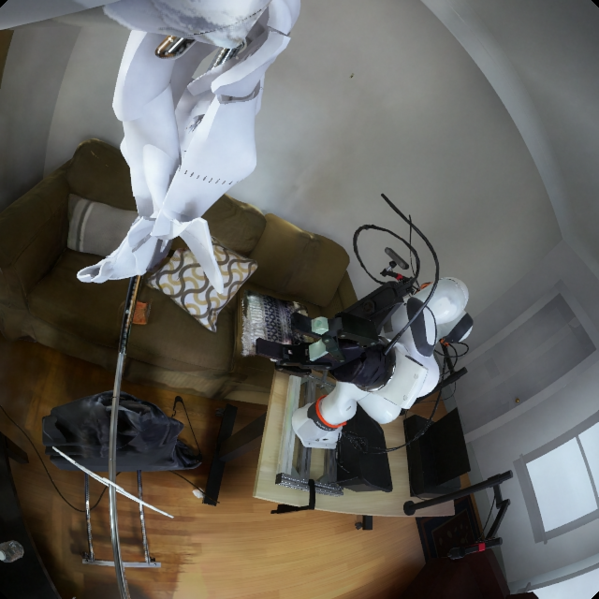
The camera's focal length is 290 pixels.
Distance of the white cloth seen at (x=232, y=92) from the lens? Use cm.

about 7.6 centimetres

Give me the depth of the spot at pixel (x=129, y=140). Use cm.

about 9.9 centimetres

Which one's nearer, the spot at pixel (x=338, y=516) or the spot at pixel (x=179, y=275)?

the spot at pixel (x=179, y=275)

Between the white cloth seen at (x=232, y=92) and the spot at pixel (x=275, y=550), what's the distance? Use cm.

about 187.1 centimetres

